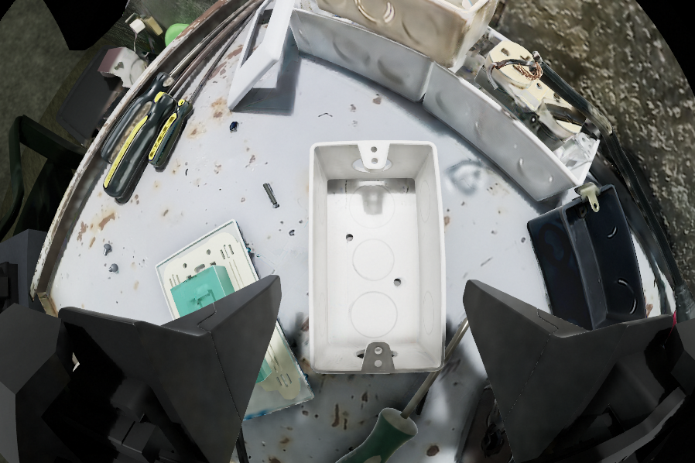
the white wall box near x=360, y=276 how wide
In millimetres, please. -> 60 mm.
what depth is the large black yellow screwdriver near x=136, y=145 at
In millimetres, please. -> 166 mm.
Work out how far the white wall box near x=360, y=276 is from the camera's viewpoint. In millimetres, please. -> 165 mm.
